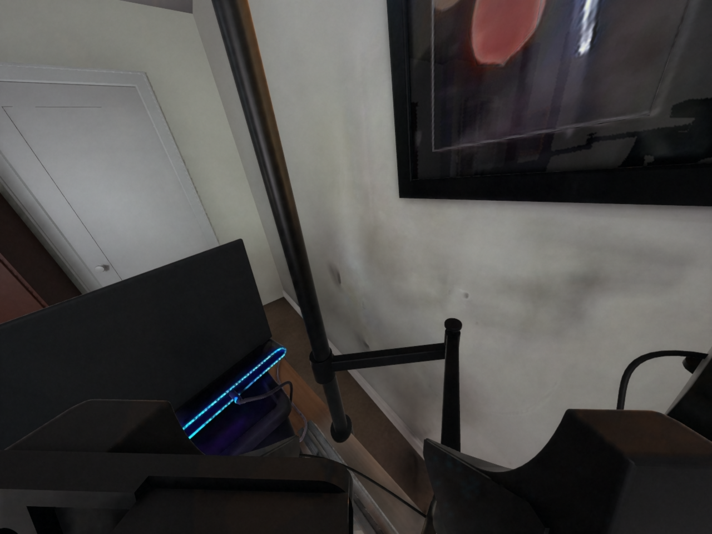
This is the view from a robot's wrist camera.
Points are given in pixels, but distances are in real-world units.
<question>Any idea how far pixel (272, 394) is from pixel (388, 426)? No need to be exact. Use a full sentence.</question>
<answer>A string stretched from pixel (272, 394) to pixel (388, 426) would measure 111 cm.</answer>
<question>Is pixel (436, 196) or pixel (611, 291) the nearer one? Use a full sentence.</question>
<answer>Comparing pixel (436, 196) and pixel (611, 291), the smaller distance from the camera belongs to pixel (611, 291).</answer>
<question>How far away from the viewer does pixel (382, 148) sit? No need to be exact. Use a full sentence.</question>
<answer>Pixel (382, 148) lies at roughly 59 cm from the camera.</answer>
